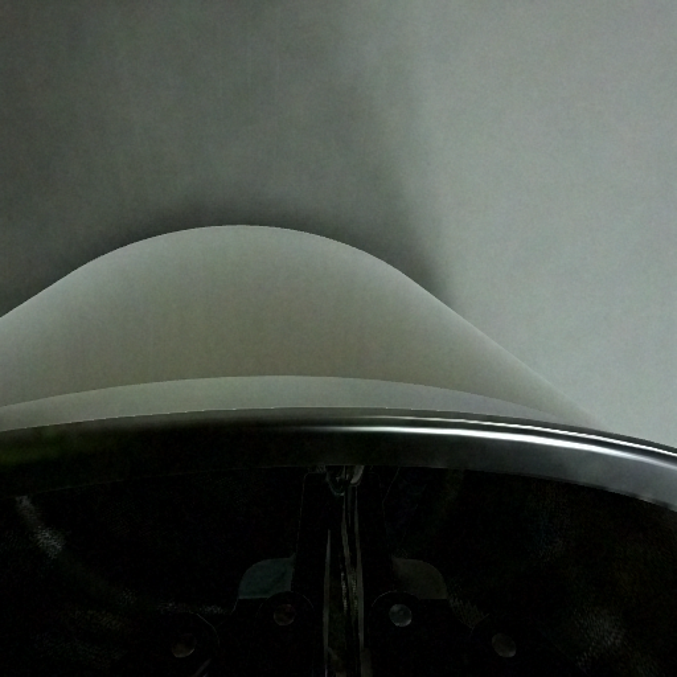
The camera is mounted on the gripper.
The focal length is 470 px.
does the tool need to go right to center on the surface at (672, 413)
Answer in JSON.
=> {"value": true}
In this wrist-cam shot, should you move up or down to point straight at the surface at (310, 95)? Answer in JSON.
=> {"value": "up"}
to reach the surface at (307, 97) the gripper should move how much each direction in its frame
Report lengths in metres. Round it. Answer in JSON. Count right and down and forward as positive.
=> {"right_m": -0.01, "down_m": -0.10, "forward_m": 0.03}
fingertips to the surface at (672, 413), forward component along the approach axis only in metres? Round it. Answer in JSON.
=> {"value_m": 0.05}
